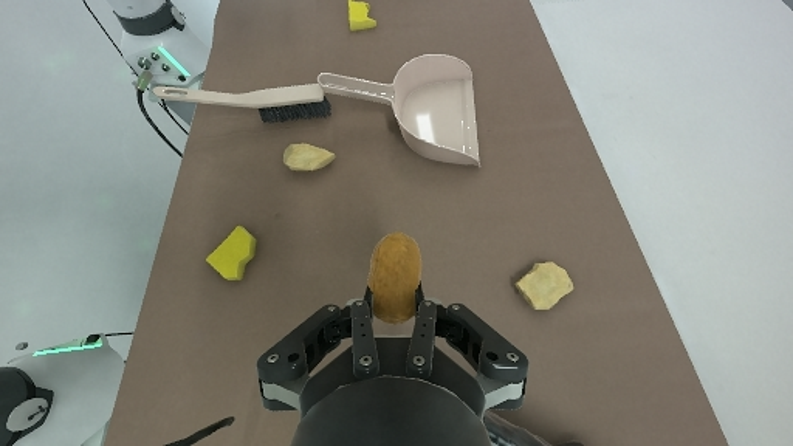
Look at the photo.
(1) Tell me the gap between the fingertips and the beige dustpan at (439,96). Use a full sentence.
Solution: From the fingertips, the distance to the beige dustpan at (439,96) comes to 44.0 cm.
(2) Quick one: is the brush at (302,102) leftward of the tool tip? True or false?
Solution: true
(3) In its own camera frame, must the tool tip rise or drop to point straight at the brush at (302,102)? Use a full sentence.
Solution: To aim directly at the brush at (302,102), the end effector must shift, in its own camera frame, up.
